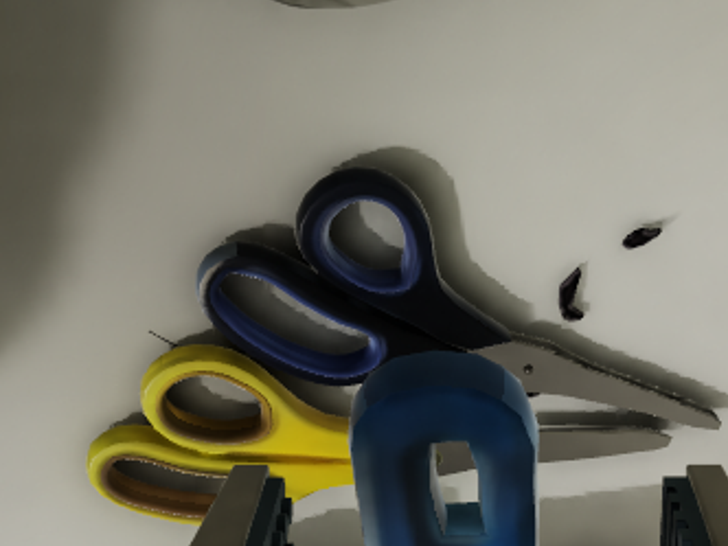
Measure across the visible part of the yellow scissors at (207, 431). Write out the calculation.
Physical size ≈ 7.6 cm
Opposite edges: (85, 461), (310, 406)
Apparent size = √((310 − 85)² + (461 − 406)²) = 232 px
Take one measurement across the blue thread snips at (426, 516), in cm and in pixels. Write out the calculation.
Physical size ≈ 2.3 cm
Opposite edges: (360, 518), (539, 515)
Apparent size = √((539 − 360)² + (518 − 515)²) = 179 px
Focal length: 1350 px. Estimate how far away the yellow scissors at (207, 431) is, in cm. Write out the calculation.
Depth = focal length × physical size / apparent size = 1350 × 7.6 / 232 = 44.2 cm
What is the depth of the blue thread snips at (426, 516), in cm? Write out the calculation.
Depth = focal length × physical size / apparent size = 1350 × 2.3 / 179 = 17.3 cm
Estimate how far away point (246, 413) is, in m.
0.464
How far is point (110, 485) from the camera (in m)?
0.455
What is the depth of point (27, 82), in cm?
38.1
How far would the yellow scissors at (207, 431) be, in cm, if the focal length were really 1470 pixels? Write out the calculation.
Depth = focal length × physical size / apparent size = 1470 × 7.6 / 232 = 48.2 cm
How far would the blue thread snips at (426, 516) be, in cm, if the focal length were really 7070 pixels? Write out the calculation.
Depth = focal length × physical size / apparent size = 7070 × 2.3 / 179 = 90.8 cm
